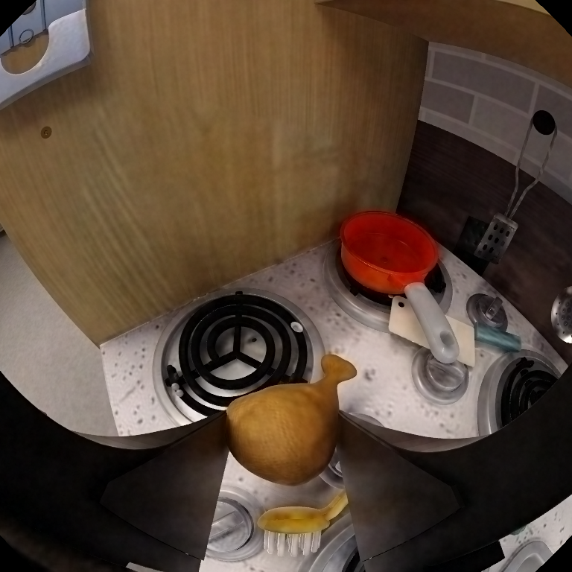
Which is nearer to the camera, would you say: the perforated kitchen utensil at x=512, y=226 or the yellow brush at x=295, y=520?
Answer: The yellow brush
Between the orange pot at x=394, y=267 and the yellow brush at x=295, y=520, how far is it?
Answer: 211 mm
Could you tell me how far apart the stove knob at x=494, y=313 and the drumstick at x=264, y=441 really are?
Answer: 232 mm
